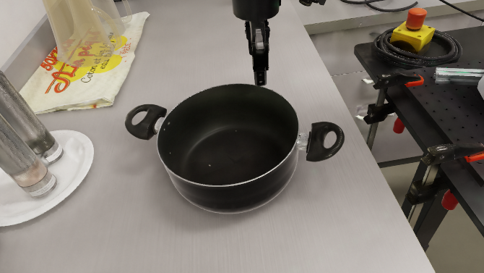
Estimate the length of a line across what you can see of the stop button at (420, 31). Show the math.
True span ~ 7.7 cm
Endpoints: (400, 24), (432, 36)
Apparent span = sqrt((432 - 400)**2 + (36 - 24)**2) = 34 px
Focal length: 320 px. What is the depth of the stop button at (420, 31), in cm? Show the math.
Distance from the camera = focal length * true span / apparent span = 320 * 7.7 / 34 = 72.5 cm
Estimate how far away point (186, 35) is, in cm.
100.7
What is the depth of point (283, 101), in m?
0.582
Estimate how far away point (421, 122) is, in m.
0.595
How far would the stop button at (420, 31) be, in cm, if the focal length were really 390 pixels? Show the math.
Distance from the camera = focal length * true span / apparent span = 390 * 7.7 / 34 = 88.3 cm
